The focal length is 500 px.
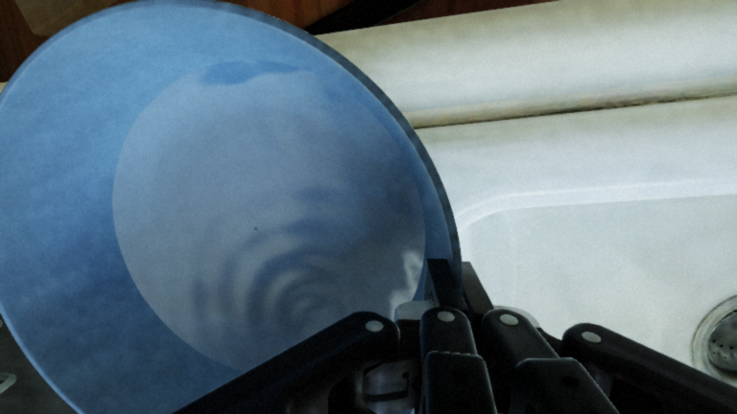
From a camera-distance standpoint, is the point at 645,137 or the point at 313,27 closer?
the point at 645,137

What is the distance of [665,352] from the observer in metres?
0.45

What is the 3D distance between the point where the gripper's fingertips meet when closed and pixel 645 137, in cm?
12.3

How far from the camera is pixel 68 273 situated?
207 millimetres

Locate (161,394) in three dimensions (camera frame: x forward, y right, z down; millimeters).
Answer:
(211, -88, 80)

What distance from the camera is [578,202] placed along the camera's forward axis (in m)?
0.24

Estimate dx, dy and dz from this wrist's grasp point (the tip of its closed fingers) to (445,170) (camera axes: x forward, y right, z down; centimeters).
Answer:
(6.8, 1.1, -4.4)

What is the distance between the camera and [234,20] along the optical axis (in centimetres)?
15.1

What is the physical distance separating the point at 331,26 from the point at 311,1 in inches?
5.45

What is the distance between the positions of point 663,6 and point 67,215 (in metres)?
0.28

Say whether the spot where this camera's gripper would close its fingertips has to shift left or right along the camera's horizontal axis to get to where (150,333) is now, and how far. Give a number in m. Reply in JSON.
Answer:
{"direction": "left", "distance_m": 0.125}

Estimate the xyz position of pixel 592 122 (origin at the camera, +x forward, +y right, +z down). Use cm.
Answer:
(22.6, 10.2, -3.9)

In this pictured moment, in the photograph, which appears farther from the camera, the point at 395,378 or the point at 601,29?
the point at 601,29

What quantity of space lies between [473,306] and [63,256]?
0.558 ft

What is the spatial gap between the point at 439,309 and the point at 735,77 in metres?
0.19

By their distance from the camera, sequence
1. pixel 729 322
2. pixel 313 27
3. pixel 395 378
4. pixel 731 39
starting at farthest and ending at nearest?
pixel 313 27 → pixel 729 322 → pixel 731 39 → pixel 395 378

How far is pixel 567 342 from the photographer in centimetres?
11.7

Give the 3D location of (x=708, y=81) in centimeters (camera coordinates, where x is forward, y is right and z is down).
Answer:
(22.3, 15.3, -5.6)

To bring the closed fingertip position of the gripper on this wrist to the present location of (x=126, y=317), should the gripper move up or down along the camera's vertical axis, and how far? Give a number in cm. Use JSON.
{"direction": "down", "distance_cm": 2.3}

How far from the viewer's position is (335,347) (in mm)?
107

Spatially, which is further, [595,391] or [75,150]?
[75,150]

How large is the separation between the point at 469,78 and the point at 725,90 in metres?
0.11

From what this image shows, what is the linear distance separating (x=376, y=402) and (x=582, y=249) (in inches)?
14.49

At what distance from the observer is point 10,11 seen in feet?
4.13

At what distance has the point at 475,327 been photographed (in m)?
0.13

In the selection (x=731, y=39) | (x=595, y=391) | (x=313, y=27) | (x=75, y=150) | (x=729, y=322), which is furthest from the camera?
(x=313, y=27)

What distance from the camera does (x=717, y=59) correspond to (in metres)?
0.22
